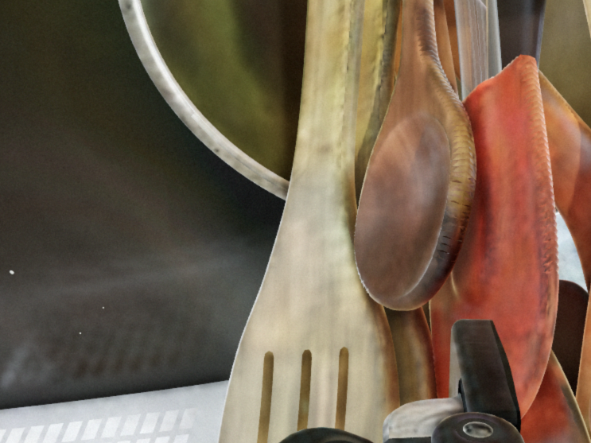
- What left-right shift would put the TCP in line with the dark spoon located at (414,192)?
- 0.8 inches to the left
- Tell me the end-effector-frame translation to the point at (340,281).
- 1.5 inches to the left / 0.5 inches down / 3.2 inches forward
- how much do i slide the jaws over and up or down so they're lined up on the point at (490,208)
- 0.1 inches to the left / 0.5 inches up
